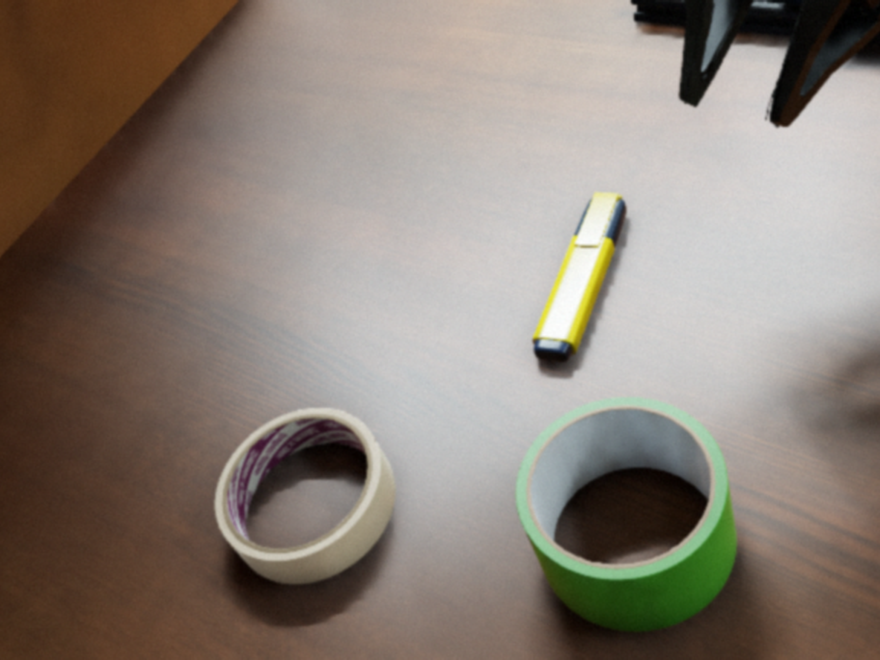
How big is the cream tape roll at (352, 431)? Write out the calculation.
True size ~ 8.7 cm
Opposite edges: (240, 554), (372, 437)
Apparent size = sqrt((372 - 240)**2 + (554 - 437)**2) = 176 px
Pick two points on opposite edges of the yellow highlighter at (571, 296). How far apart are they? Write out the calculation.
True size ~ 2.5 cm
Opposite edges: (551, 289), (592, 305)
Apparent size = sqrt((592 - 551)**2 + (305 - 289)**2) = 44 px
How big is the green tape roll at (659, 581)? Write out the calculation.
True size ~ 10.1 cm
Opposite edges: (584, 405), (681, 621)
Apparent size = sqrt((681 - 584)**2 + (621 - 405)**2) = 237 px
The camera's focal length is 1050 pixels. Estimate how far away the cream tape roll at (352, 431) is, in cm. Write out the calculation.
Distance = focal length * true size / apparent size = 1050 * 8.7 / 176 = 51.9 cm
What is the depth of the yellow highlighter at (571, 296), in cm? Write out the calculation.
Distance = focal length * true size / apparent size = 1050 * 2.5 / 44 = 59.7 cm
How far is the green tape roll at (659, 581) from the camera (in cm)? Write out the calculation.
Distance = focal length * true size / apparent size = 1050 * 10.1 / 237 = 44.7 cm
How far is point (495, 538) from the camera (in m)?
0.50
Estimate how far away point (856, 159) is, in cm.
58.8
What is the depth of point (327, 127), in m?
0.76
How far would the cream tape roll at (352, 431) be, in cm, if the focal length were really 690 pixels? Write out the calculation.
Distance = focal length * true size / apparent size = 690 * 8.7 / 176 = 34.1 cm
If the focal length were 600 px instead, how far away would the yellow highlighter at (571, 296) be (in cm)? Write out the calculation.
Distance = focal length * true size / apparent size = 600 * 2.5 / 44 = 34.1 cm
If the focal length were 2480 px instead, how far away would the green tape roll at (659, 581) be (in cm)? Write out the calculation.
Distance = focal length * true size / apparent size = 2480 * 10.1 / 237 = 105.7 cm
